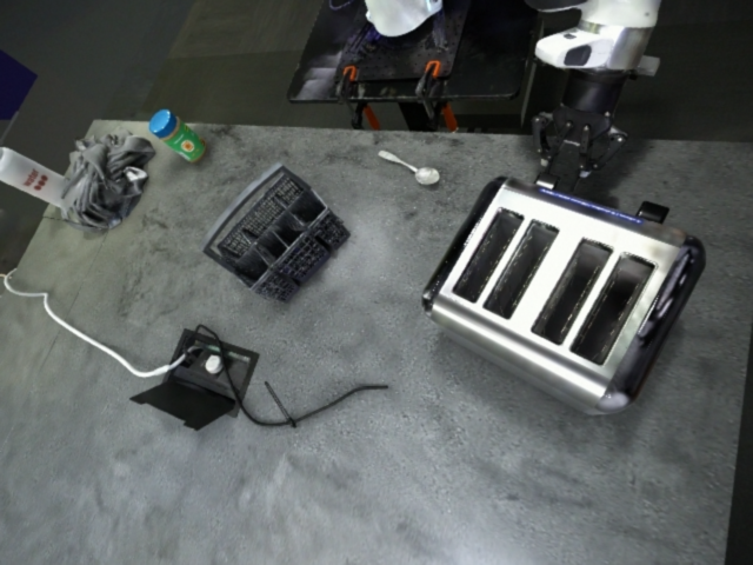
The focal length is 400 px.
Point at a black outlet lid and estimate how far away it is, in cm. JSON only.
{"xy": [184, 398], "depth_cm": 83.7}
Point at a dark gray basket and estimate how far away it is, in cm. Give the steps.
Location: (279, 241)
Opposite edges: (236, 277), (316, 193)
Apparent size = √((316 − 236)² + (277 − 193)²) = 116 px
Physical size ≈ 23.1 cm
Depth = focal length × physical size / apparent size = 400 × 23.1 / 116 = 79.7 cm
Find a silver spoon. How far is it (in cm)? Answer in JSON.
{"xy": [426, 175], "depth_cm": 82.8}
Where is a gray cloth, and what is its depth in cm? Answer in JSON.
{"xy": [104, 188], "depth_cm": 113.2}
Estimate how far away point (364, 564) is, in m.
0.642
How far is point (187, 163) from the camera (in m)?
1.125
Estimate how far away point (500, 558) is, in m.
0.581
